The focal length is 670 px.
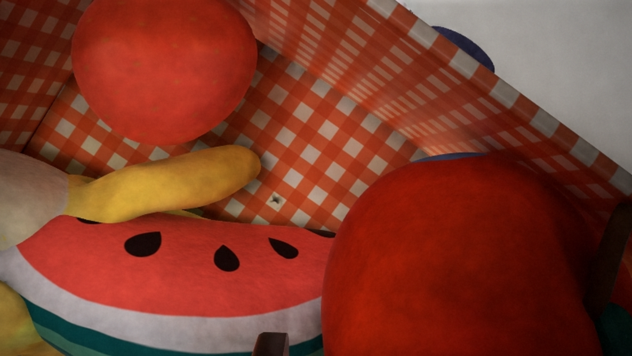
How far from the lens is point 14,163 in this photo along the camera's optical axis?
20.0cm

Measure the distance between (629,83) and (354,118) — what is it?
0.321 feet

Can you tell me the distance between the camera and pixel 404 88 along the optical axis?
0.173m

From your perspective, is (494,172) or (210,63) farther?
(210,63)

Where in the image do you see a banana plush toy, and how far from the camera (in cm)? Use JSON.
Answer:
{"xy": [51, 193], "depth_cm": 19.6}

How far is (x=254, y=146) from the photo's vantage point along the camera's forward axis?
0.240m

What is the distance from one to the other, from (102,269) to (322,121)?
0.092 meters

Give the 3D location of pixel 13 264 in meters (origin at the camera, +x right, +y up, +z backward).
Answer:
(-0.083, -0.024, -0.184)

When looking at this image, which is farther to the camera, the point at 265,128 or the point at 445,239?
the point at 265,128

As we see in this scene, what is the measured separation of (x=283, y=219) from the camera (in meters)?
0.245

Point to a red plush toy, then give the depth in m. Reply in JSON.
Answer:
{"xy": [137, 48], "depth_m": 0.177}

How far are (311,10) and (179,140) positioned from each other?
6.0 centimetres

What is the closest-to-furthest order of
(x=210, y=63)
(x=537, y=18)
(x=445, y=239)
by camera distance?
(x=445, y=239) → (x=210, y=63) → (x=537, y=18)

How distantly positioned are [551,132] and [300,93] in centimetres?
11.1

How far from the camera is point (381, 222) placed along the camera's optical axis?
0.516 feet

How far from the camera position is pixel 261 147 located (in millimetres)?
240

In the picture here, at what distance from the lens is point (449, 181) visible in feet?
0.517

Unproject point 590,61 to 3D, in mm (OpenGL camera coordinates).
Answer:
(96, 41, -236)

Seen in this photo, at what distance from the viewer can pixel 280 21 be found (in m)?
0.189
